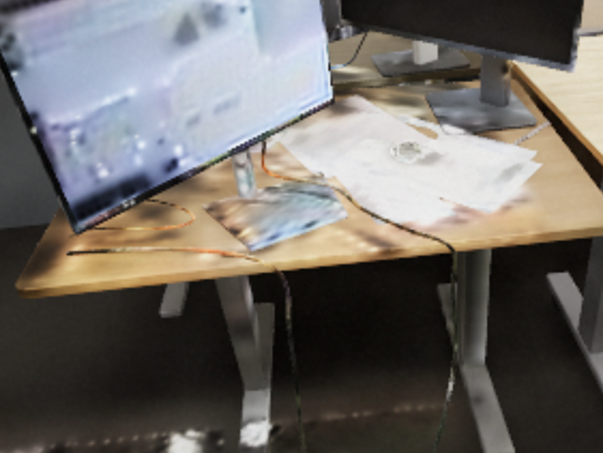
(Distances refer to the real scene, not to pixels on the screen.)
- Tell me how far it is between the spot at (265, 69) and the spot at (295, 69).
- I'd say 68 mm.
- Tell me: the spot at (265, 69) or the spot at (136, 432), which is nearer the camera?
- The spot at (265, 69) is nearer.
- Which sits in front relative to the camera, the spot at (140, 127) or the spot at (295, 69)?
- Should be the spot at (140, 127).
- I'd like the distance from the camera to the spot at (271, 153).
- That's 1231 mm.
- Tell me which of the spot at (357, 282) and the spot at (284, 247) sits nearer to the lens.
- The spot at (284, 247), I think.
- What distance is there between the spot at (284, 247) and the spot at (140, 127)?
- Just about 306 mm.
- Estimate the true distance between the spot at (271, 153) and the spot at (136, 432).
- Close to 883 mm.
